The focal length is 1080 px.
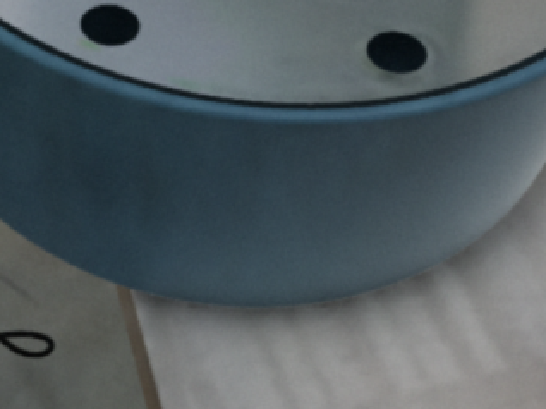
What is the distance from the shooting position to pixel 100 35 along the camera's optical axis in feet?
0.598

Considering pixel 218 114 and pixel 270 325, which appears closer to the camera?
pixel 218 114

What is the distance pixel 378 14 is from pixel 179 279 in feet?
0.157

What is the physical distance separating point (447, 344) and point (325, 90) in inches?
2.22

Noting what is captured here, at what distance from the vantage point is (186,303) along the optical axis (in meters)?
0.161

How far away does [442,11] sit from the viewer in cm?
13.2

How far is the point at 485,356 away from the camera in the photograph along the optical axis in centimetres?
16.3

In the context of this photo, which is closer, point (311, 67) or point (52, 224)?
point (311, 67)

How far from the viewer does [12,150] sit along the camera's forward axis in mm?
139

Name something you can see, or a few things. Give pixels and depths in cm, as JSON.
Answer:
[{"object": "blue grey round drip tray", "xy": [327, 177], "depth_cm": 12.9}]

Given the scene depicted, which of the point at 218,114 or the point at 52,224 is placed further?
the point at 52,224

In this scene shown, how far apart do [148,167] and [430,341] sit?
0.057 m

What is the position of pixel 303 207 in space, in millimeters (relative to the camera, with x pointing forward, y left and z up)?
(135, -4, 0)

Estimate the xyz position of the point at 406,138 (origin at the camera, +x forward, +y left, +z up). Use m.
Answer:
(0.125, -0.015, 0.008)

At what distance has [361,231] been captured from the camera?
144 mm

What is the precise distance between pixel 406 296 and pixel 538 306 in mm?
20

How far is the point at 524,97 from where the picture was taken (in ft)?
0.421

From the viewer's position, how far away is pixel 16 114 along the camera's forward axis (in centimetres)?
13.1
